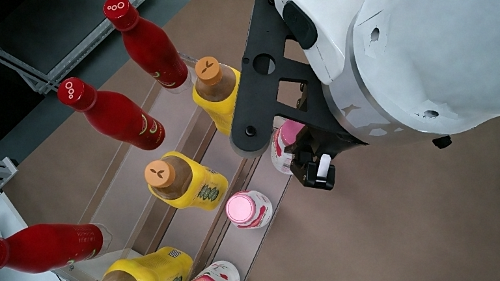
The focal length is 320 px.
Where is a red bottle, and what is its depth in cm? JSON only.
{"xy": [49, 253], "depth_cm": 32.7}
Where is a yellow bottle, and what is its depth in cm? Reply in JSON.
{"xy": [211, 185], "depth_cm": 44.8}
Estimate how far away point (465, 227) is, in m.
0.569
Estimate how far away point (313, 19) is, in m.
0.178
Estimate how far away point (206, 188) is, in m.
0.435
